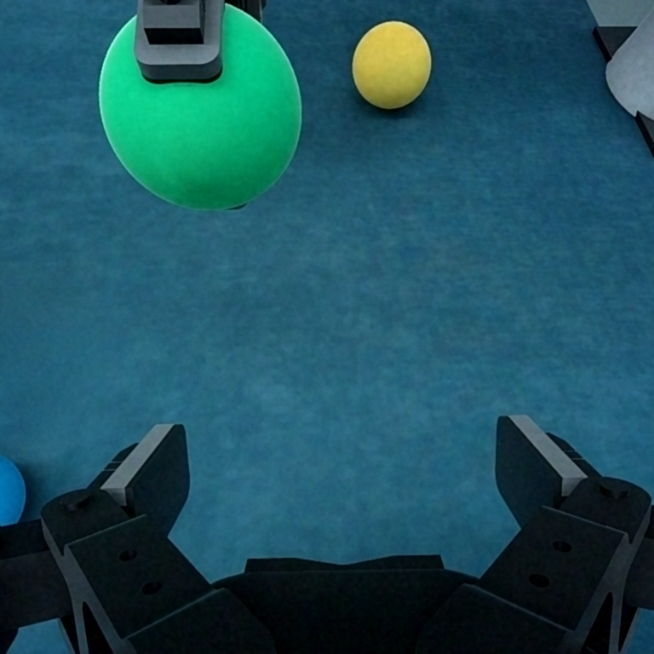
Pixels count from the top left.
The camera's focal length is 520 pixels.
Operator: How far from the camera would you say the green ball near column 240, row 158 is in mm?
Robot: 151 millimetres
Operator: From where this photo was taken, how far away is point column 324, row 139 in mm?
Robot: 417 millimetres
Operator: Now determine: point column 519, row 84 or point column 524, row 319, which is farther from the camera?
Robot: point column 519, row 84
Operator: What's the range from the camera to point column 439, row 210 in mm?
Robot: 384 millimetres
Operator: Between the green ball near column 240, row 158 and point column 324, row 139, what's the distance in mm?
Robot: 286 millimetres
